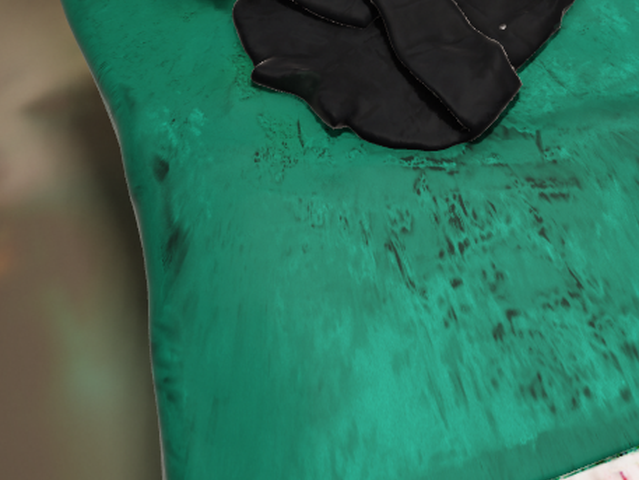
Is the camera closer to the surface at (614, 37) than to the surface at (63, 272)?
Yes.

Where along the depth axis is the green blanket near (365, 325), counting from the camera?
1.24m.

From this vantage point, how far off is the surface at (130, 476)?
1.75m.

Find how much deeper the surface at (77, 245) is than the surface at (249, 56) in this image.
0.52m.

